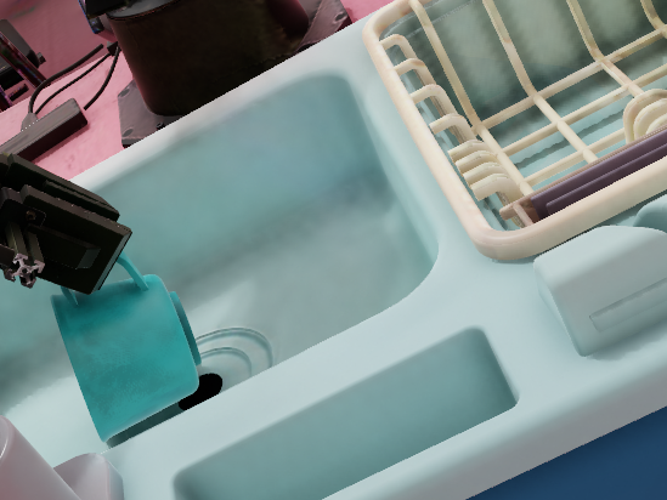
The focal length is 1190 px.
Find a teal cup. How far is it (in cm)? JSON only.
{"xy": [143, 336], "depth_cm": 44.8}
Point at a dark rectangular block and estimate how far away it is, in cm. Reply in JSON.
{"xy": [47, 132], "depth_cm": 80.5}
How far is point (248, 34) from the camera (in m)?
0.680
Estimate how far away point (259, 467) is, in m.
0.347
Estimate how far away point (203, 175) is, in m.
0.531
